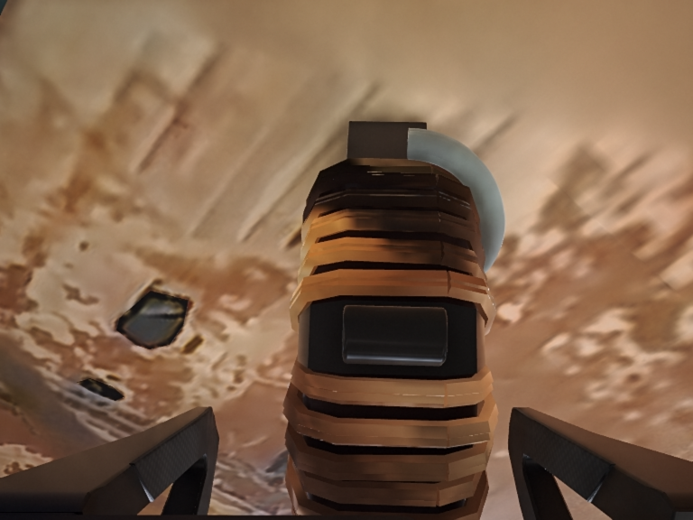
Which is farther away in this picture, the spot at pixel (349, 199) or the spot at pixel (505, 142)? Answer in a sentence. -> Comparing the spot at pixel (505, 142) and the spot at pixel (349, 199), the more distant object is the spot at pixel (505, 142).
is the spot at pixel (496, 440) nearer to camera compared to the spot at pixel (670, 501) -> Nope.
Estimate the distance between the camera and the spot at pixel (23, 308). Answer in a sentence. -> Relative to the camera, the spot at pixel (23, 308) sits at a depth of 26.6 cm.
